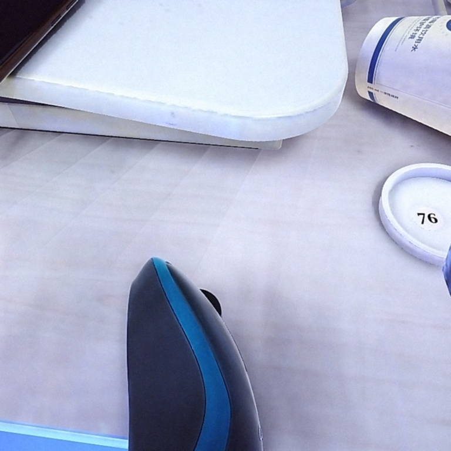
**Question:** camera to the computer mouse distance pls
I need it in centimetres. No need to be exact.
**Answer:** 13

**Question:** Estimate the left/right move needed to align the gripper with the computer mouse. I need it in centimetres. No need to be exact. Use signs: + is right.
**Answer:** -1

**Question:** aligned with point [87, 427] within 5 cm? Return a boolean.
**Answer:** False

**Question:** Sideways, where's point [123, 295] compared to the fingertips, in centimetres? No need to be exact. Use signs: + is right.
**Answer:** -5

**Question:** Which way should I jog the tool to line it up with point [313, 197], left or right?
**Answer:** right

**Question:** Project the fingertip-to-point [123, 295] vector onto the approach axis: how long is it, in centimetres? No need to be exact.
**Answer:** 9

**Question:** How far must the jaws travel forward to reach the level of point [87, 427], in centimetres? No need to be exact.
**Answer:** 3

